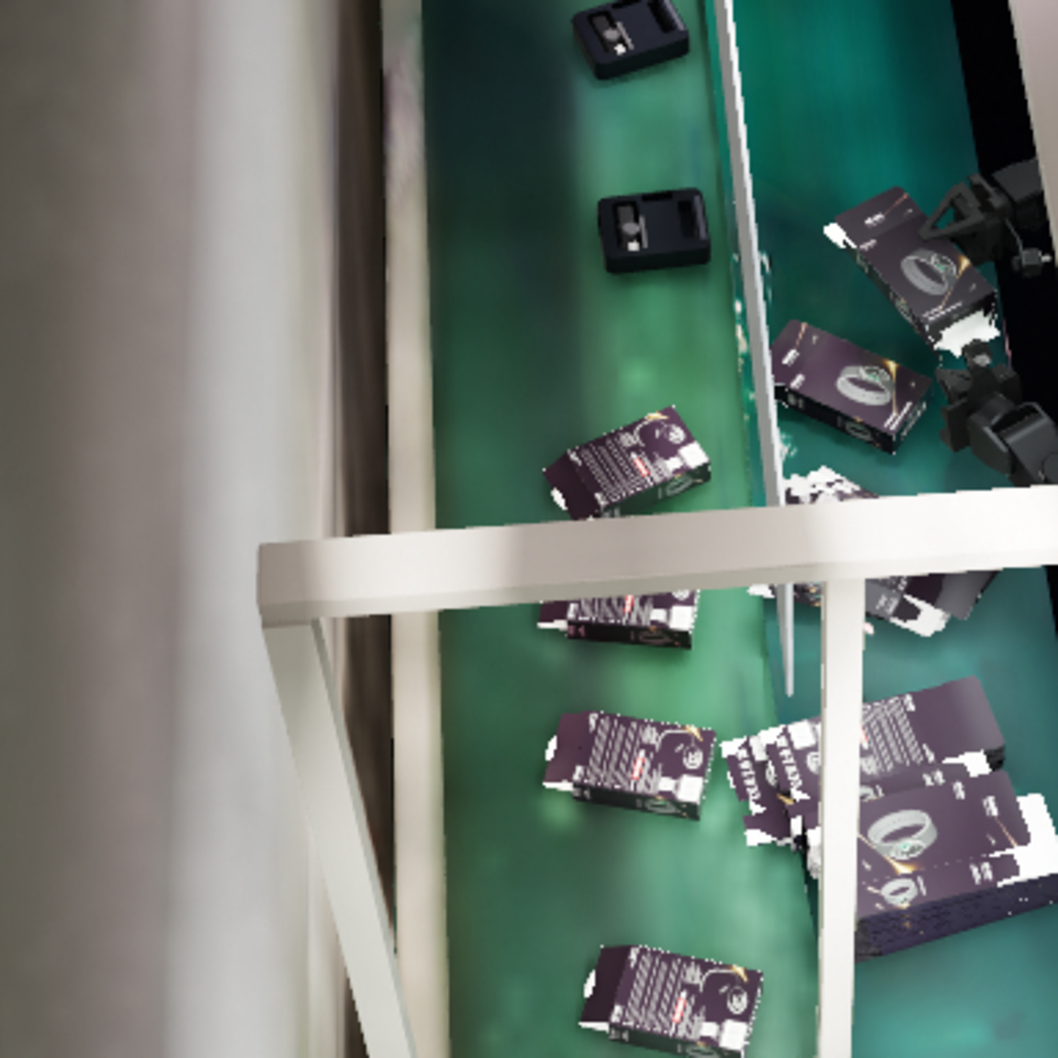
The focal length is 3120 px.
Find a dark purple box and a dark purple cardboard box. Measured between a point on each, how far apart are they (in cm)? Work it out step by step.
Dark purple box: pixel (635, 767), depth ~ 359.4 cm
Dark purple cardboard box: pixel (960, 293), depth ~ 371.6 cm
Difference across the image ~ 67.7 cm
Depth difference = 371.6 - 359.4 = 12.2 cm
Total distance = sqrt(difference across the image**2 + depth difference**2) = sqrt(67.7**2 + 12.2**2) = 68.8 cm
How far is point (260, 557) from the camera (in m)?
2.442
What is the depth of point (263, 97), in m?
3.442
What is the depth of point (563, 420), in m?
3.945
